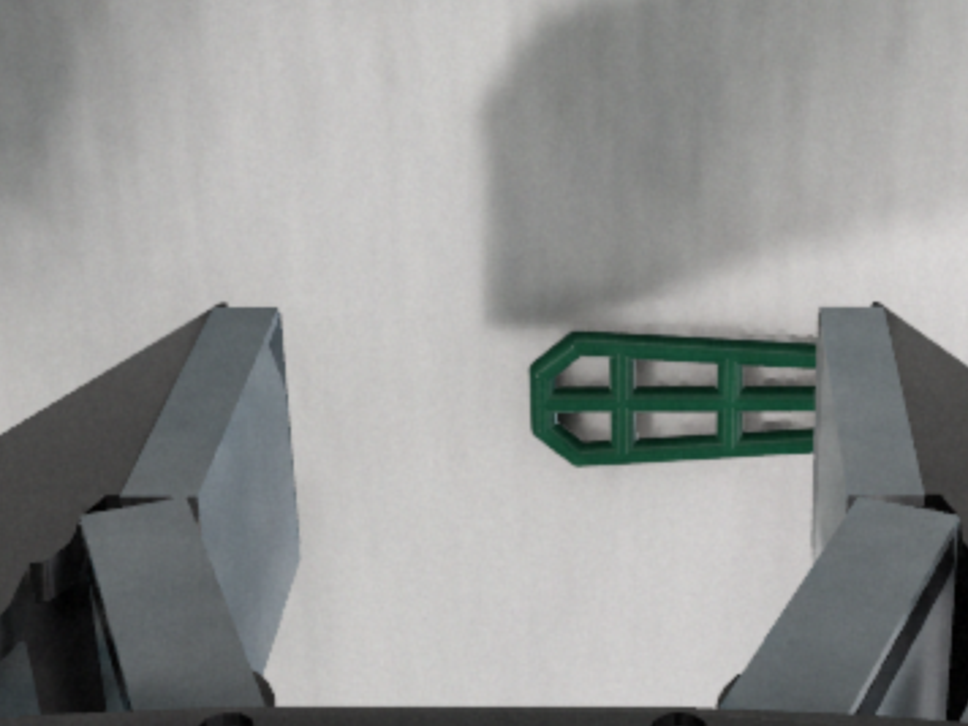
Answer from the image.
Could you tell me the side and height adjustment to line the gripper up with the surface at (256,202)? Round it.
Jog 3 centimetres left and 1 centimetre up.
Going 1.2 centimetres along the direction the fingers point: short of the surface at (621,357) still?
Yes
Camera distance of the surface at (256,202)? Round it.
23 centimetres or so.
